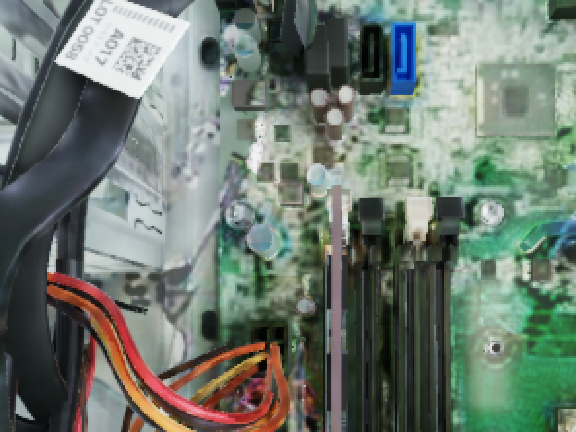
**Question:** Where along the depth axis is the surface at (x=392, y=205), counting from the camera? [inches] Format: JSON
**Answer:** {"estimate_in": 5.7}

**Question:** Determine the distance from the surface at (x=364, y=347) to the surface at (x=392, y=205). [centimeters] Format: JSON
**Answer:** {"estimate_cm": 4.2}

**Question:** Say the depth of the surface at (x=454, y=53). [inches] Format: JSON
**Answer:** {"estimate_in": 6.0}

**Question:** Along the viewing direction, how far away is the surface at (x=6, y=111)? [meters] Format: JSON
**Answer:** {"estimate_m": 0.093}

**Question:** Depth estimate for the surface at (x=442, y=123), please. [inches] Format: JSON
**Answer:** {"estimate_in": 5.8}

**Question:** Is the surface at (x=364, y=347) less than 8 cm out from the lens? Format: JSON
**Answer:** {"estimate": false}

